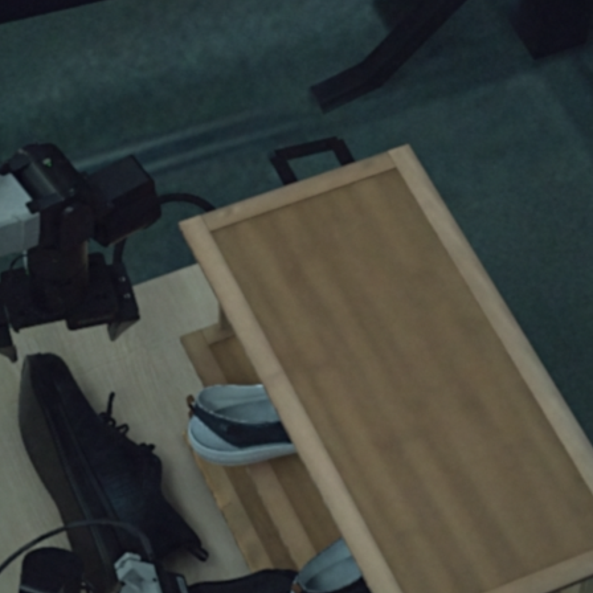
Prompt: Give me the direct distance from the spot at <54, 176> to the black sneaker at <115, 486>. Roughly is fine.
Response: 0.4 m

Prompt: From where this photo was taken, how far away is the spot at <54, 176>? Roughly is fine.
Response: 2.1 m

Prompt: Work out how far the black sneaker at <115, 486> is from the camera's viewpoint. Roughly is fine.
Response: 2.3 m

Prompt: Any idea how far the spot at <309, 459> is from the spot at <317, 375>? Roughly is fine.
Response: 0.1 m

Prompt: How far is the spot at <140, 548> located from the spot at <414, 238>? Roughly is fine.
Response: 0.4 m

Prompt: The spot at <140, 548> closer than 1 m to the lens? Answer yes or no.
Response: no

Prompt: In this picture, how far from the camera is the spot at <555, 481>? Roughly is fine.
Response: 2.0 m

